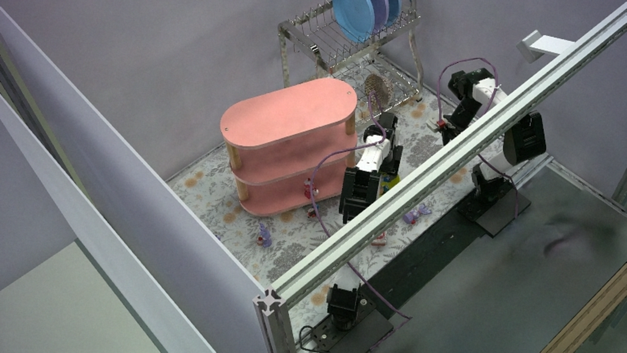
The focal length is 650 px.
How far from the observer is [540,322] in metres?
1.809

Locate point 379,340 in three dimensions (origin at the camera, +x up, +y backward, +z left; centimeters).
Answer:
(-45.1, -179.2, -18.1)

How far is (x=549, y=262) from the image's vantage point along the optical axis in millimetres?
1919

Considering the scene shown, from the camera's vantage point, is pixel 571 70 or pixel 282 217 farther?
pixel 282 217

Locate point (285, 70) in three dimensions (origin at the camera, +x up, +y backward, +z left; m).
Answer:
(0.355, -2.184, 0.095)

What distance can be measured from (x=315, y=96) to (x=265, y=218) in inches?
17.41

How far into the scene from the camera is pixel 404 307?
6.103ft

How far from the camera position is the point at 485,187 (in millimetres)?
1979

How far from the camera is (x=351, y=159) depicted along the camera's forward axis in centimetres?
210.3

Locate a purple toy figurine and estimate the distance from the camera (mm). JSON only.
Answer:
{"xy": [260, 241], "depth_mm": 1995}

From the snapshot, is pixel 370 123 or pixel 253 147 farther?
pixel 370 123

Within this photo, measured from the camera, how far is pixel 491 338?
1789 millimetres

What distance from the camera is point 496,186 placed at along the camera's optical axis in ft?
6.501

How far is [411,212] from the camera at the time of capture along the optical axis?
2017 mm

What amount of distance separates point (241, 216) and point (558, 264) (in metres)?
0.974

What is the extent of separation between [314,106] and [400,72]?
0.710 meters

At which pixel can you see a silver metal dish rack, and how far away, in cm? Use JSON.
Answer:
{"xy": [313, 51], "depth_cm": 192.4}

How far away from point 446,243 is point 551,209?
1.180 feet

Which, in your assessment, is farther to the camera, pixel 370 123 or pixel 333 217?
pixel 370 123
